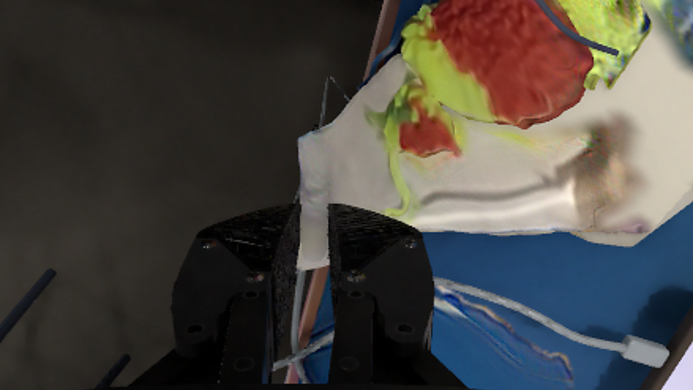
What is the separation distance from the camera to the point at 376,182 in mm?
237

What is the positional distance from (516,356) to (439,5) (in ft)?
0.595

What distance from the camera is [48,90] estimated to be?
3.136 ft

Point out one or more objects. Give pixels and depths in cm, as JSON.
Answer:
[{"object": "white charging plug", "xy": [648, 348], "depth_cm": 24.0}, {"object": "white charging cable", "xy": [528, 310], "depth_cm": 23.5}]

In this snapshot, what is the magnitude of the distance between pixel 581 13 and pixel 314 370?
211mm

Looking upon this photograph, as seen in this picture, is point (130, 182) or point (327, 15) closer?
point (327, 15)

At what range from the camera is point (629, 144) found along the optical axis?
0.235 meters

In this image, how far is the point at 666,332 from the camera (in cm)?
27.7

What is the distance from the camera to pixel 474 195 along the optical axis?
245 millimetres

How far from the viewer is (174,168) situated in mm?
1013

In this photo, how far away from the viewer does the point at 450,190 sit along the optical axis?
0.244m

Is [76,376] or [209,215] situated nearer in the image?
[209,215]

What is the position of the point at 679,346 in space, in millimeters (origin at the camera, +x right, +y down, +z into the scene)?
(146, 66, 240)

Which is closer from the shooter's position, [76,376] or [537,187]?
[537,187]

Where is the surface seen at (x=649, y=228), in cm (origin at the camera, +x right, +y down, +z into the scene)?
(14.1, 1.5, 25.1)

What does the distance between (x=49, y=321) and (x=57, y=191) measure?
0.304 meters

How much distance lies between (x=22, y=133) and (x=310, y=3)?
0.594 metres

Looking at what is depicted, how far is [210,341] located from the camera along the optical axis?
0.112m
